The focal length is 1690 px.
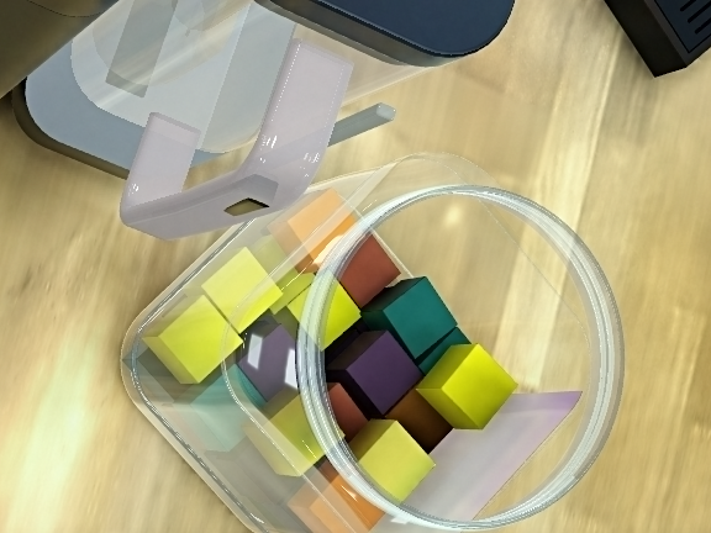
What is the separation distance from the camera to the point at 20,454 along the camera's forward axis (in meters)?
0.70

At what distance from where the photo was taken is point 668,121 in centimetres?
83.6

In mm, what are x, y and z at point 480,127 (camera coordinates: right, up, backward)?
(59, 65, -796)

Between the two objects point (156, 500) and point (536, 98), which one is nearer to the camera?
point (156, 500)

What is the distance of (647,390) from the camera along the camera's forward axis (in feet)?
2.69

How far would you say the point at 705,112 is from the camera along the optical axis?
845 millimetres

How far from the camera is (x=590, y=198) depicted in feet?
2.68

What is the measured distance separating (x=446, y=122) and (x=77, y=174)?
6.97 inches

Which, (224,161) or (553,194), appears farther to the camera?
(553,194)

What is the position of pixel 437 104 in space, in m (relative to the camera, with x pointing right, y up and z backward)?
(0.038, 0.075, -0.788)

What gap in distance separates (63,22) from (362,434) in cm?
24.0

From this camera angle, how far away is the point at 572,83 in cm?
81.7

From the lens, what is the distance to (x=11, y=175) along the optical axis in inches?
27.90

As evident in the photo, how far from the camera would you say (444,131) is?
0.79 meters

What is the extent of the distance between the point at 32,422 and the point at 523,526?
236 mm

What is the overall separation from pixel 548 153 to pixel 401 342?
0.15 m

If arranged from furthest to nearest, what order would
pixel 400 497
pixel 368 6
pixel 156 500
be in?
pixel 156 500
pixel 400 497
pixel 368 6

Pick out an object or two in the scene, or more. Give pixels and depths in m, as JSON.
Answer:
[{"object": "green cube", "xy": [400, 312], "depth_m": 0.713}, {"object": "yellow cube", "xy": [468, 389], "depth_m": 0.694}, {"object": "dark purple cube", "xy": [364, 378], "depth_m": 0.705}]
